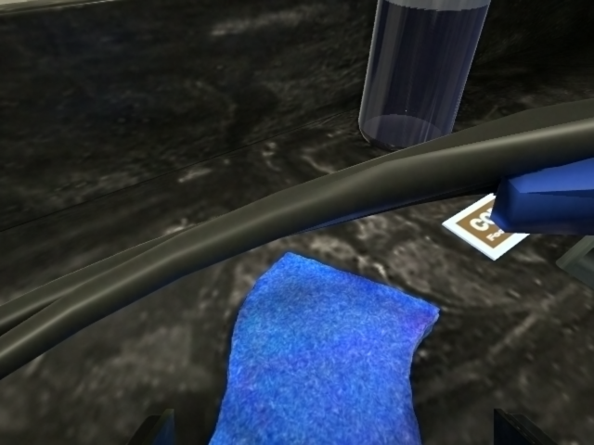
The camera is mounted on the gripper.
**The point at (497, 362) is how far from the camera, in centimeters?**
14.4 centimeters.

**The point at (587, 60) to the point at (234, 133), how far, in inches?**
16.2 inches.

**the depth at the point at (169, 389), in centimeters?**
13.5 centimeters.

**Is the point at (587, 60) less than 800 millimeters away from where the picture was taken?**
Yep.

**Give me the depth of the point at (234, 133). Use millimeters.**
249 millimeters.

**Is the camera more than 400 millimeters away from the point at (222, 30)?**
Nope.

